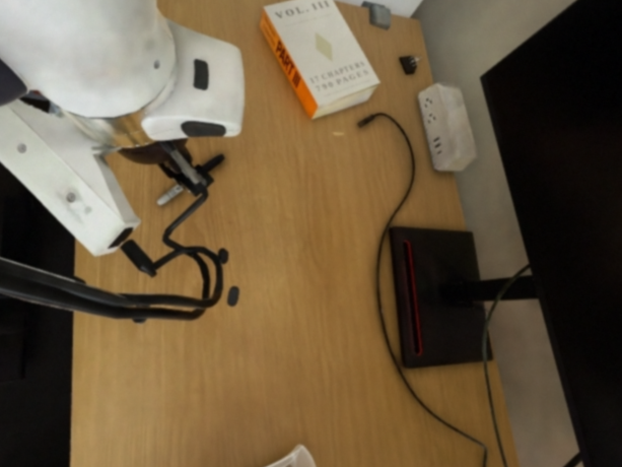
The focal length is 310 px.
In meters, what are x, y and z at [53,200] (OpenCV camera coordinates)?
(-0.188, -0.024, 0.210)

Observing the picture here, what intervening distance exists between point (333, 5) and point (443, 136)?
35.0 cm

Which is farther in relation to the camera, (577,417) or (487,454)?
(487,454)

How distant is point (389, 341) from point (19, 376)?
1.129 metres

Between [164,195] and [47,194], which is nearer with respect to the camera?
[47,194]

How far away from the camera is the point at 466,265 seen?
656 mm

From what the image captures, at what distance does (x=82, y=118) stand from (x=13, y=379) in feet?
3.845

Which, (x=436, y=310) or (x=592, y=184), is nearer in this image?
(x=592, y=184)

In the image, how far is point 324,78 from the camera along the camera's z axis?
1.970 ft

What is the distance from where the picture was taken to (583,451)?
1.195ft

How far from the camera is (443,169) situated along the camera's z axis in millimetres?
691

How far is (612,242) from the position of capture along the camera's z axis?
13.41 inches

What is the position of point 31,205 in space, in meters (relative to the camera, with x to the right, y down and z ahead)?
(-0.990, -0.098, 1.015)

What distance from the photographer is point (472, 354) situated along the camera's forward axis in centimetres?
60.6

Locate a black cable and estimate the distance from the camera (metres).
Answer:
(367, 121), 0.660 metres

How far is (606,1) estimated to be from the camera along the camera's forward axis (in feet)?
1.126

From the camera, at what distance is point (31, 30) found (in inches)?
4.52

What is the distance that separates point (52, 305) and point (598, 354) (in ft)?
1.579

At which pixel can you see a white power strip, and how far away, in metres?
(452, 144), 0.674 metres
